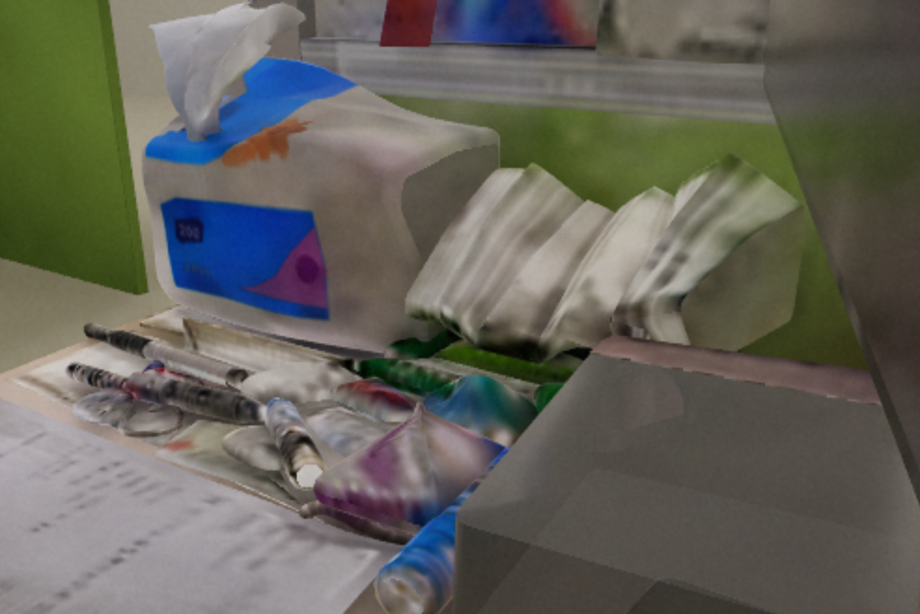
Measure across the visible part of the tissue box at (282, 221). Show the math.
True size ≈ 16.5 cm
Edge pixels: (246, 328), (333, 72)
Size in the image = √((333 - 246)² + (328 - 72)²) = 270 px
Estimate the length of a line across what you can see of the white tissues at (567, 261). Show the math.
True size ≈ 17.8 cm
Edge pixels: (423, 268), (802, 250)
Size in the image = √((802 - 423)² + (268 - 250)²) = 379 px
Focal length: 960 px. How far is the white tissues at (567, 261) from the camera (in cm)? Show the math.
Depth = focal length × true size / size in the image = 960 × 17.8 / 379 = 45.1 cm
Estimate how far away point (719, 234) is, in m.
0.42
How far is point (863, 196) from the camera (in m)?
0.18
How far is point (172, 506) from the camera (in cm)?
41.5
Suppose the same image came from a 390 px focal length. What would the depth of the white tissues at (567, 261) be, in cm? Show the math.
Depth = focal length × true size / size in the image = 390 × 17.8 / 379 = 18.3 cm
